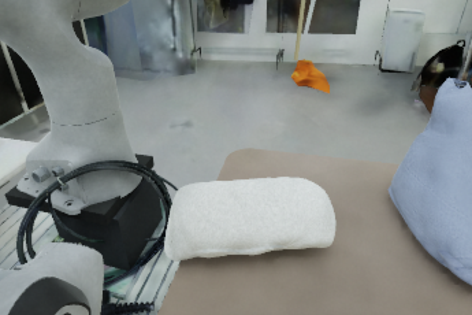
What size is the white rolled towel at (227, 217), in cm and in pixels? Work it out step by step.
True size ~ 21.3 cm
Endpoints: (168, 223), (333, 209)
Apparent size = sqrt((333 - 168)**2 + (223 - 209)**2) = 166 px
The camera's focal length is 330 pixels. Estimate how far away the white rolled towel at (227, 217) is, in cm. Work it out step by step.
Depth = focal length * true size / apparent size = 330 * 21.3 / 166 = 42.3 cm
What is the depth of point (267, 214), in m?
0.408
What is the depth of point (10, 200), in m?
0.569
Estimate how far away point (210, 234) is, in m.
0.407
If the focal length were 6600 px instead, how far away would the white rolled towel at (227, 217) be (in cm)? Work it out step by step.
Depth = focal length * true size / apparent size = 6600 * 21.3 / 166 = 846.9 cm
